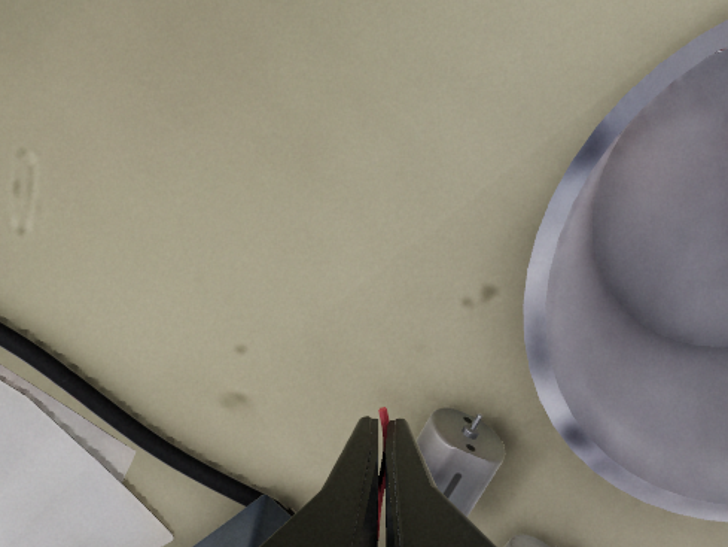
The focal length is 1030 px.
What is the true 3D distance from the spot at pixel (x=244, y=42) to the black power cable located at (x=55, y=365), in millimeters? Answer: 109
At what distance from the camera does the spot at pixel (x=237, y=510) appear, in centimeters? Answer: 31.9
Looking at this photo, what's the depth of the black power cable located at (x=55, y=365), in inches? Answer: 11.7
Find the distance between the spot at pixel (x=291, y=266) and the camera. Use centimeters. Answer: 28.5
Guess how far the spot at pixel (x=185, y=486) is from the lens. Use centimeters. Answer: 31.7
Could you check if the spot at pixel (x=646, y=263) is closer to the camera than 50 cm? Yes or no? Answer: Yes.
